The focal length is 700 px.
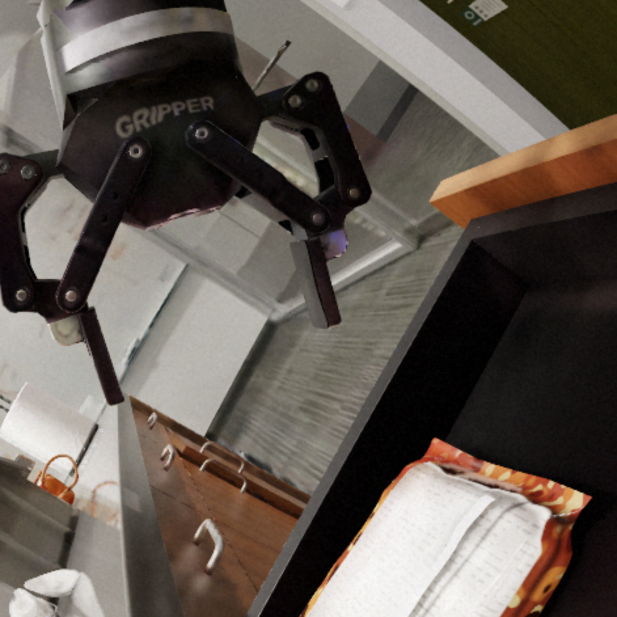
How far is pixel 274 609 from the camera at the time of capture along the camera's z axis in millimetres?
375

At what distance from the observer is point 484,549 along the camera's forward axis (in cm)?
26.0

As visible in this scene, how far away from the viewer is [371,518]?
1.153 feet

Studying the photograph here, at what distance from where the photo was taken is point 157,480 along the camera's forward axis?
972 millimetres

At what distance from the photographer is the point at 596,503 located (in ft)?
0.863

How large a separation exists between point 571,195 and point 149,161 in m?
0.205

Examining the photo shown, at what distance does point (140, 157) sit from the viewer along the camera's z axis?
251 millimetres

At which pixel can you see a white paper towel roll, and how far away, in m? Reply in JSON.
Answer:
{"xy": [64, 429], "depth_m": 1.632}

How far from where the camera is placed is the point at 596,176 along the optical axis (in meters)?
0.308

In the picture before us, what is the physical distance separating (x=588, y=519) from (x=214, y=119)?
8.71 inches

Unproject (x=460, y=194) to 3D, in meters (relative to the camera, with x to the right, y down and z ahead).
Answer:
(0.091, -0.071, 0.415)

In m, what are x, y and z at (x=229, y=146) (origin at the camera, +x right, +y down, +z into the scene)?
(-0.031, -0.062, 0.261)

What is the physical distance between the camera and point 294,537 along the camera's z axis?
0.391 meters
